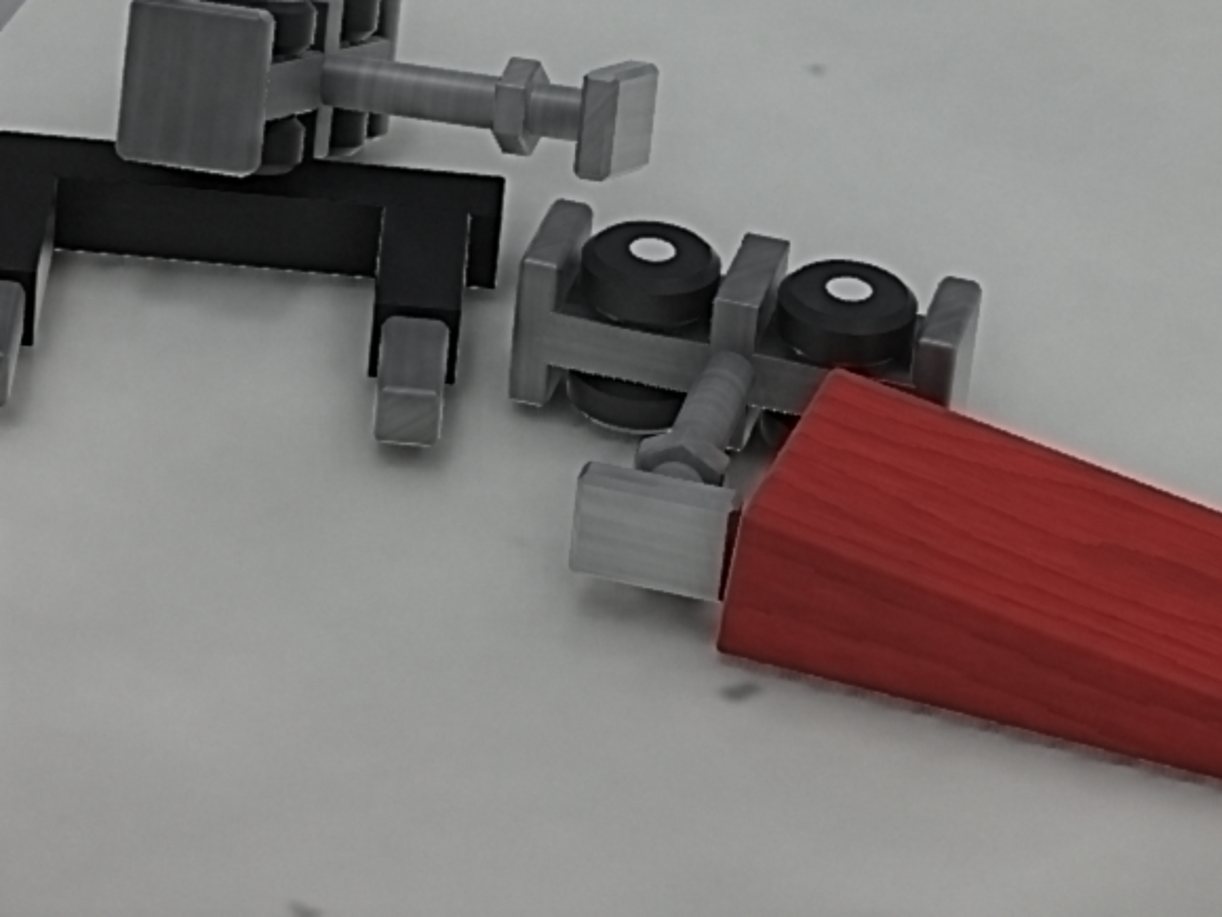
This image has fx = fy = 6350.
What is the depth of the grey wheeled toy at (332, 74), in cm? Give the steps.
Physical size ≈ 4.9 cm
Edge pixels: (122, 72), (656, 78)
Apparent size = √((656 - 122)² + (78 - 72)²) = 534 px
Depth = focal length · physical size / apparent size = 6350 · 4.9 / 534 = 58.3 cm
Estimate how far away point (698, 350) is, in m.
0.563
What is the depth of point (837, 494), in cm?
53.7
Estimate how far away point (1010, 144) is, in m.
0.627
